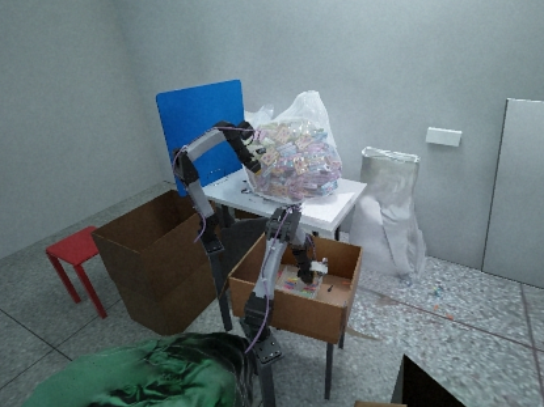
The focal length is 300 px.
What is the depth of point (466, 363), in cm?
164.2
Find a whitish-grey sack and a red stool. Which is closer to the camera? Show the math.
Whitish-grey sack: at (374, 223), depth ≈ 210.3 cm
Red stool: at (76, 244), depth ≈ 179.1 cm
Comparison: 179.1 < 210.3
Closer: red stool
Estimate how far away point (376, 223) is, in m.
2.094
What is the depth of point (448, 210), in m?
2.153
